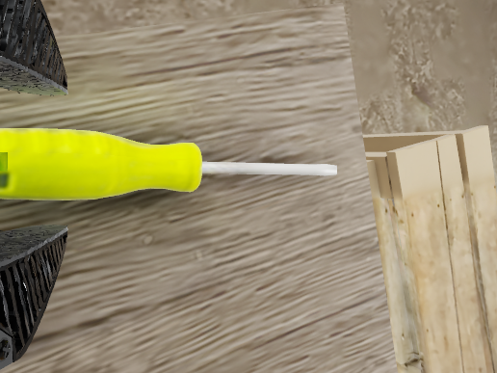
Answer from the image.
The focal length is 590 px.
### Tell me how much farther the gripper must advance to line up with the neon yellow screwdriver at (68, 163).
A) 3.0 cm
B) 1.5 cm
B

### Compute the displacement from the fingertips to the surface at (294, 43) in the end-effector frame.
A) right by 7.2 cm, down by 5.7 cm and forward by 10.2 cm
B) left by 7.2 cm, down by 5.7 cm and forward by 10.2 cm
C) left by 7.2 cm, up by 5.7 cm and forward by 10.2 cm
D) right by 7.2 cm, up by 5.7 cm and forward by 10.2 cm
D

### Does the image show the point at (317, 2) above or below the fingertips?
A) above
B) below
A

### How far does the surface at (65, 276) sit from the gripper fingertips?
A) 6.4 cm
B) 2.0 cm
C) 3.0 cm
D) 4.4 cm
A

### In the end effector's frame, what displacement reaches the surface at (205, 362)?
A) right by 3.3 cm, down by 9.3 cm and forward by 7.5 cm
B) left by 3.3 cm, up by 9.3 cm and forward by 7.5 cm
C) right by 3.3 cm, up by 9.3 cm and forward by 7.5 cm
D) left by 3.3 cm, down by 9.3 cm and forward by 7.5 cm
A

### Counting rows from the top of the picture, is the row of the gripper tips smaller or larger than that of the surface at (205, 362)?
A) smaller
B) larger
A

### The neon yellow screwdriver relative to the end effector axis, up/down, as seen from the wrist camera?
Down by 0.1 cm.

